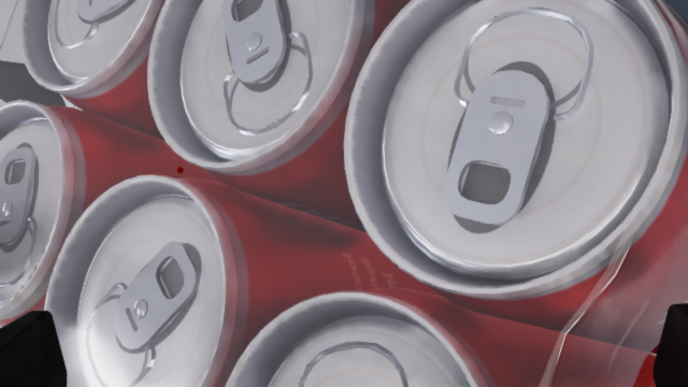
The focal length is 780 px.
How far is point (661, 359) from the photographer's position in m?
0.117

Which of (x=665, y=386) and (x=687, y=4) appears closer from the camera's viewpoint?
(x=665, y=386)

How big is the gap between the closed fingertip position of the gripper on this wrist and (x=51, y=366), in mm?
45

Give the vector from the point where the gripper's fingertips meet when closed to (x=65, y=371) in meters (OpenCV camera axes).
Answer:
(-0.045, 0.005, 0.002)

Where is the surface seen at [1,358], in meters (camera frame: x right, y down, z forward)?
(-0.043, 0.021, 0.098)

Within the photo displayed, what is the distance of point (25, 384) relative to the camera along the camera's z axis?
105mm

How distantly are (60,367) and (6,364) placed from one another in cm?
1.9

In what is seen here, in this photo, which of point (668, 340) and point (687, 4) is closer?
point (668, 340)

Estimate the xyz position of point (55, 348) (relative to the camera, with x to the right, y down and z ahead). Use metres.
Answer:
(-0.043, 0.023, 0.116)

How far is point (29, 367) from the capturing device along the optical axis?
106mm

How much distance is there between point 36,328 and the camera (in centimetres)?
10.9

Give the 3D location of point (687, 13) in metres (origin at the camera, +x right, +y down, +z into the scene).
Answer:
(0.111, -0.058, 0.255)

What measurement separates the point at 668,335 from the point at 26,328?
3.57 inches

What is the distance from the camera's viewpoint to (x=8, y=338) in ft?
0.334

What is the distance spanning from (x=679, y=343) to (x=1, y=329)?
9.4cm

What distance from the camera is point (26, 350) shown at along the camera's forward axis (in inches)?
4.15

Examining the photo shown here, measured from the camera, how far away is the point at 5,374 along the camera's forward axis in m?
0.099

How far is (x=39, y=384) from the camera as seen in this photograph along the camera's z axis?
110mm

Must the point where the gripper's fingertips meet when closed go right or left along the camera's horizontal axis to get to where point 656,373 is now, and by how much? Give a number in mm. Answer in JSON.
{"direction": "right", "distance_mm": 45}

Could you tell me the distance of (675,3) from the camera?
25.8 centimetres
